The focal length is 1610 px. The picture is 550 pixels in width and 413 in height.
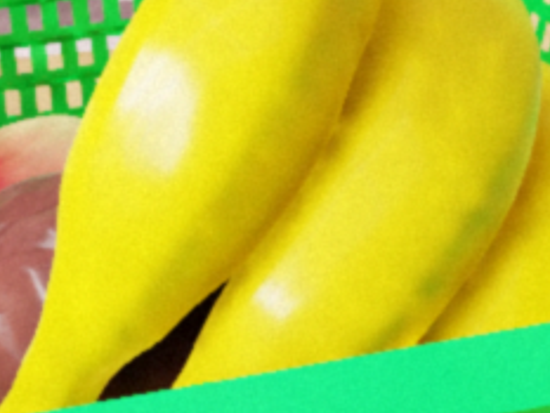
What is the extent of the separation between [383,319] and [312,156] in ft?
0.09

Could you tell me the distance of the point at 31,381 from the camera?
24.1 centimetres

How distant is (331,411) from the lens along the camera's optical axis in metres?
0.17

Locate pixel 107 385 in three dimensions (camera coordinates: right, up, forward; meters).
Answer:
(-0.026, -0.028, 0.253)

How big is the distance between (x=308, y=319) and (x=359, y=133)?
3.2 cm

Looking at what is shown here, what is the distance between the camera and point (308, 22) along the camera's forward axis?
9.50 inches

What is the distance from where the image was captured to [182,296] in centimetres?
23.8

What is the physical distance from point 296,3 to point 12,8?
0.17 meters

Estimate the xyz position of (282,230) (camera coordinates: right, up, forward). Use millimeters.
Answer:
(1, -4, 242)

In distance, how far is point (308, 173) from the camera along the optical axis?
0.811ft

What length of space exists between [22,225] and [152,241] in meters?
0.05

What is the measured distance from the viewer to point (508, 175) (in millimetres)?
255

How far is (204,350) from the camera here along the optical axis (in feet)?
0.79

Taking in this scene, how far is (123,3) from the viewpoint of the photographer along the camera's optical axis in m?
0.63

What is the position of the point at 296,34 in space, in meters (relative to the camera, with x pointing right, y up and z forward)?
(0.003, 0.026, 0.239)

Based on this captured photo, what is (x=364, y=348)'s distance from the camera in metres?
0.23
